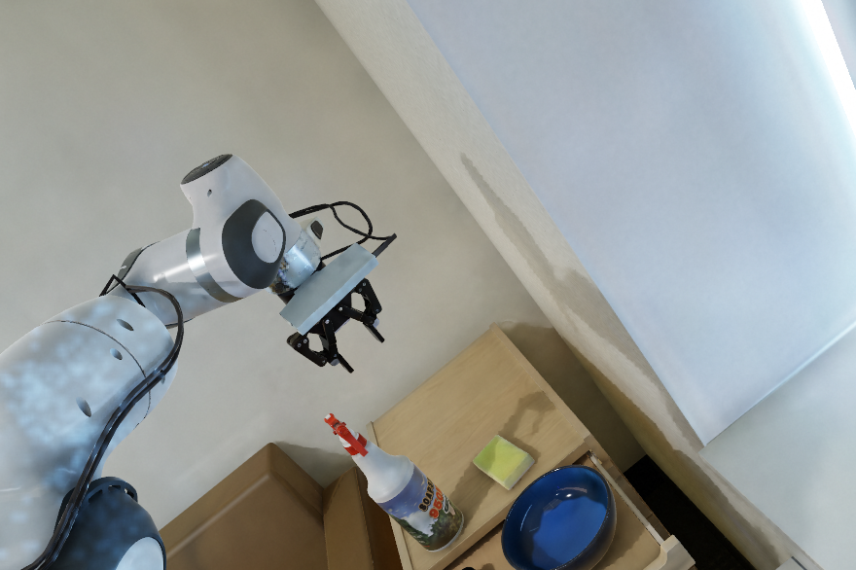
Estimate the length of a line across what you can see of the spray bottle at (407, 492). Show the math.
Real size: about 8.4 cm
Opposite edges: (387, 513), (425, 475)
Size in the image = sqrt((425 - 387)^2 + (513 - 475)^2) = 54 px
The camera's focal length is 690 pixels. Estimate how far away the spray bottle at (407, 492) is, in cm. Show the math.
Depth = focal length * real size / size in the image = 690 * 8.4 / 54 = 107.3 cm
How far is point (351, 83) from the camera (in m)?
1.405
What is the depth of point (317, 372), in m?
1.581
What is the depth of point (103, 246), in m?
1.371
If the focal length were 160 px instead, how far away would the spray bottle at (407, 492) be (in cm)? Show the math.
Depth = focal length * real size / size in the image = 160 * 8.4 / 54 = 24.9 cm
